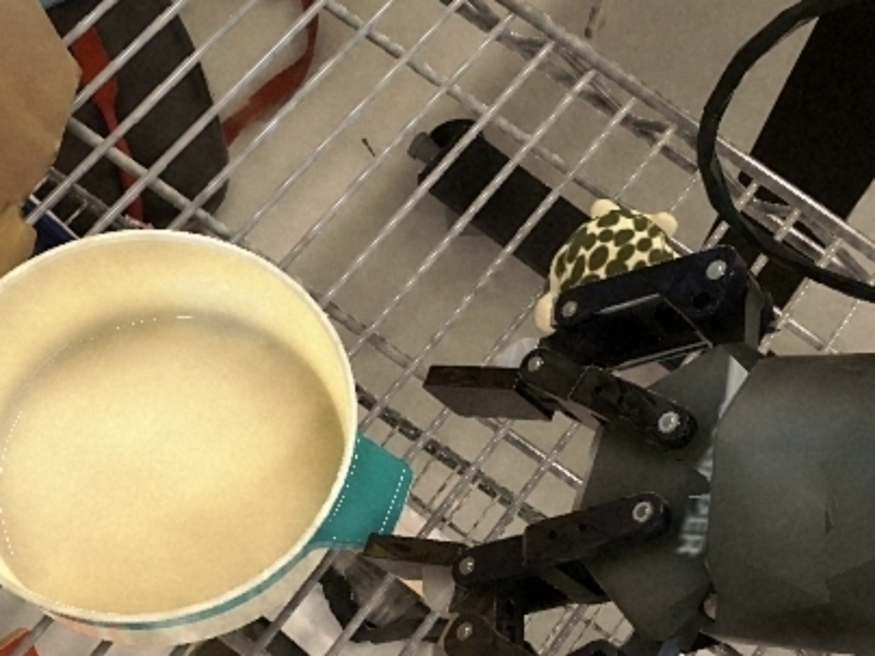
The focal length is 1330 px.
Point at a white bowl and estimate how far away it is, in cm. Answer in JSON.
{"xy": [170, 494], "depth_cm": 44.7}
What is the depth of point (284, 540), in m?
0.449
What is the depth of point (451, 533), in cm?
119.3
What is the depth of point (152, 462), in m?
0.450
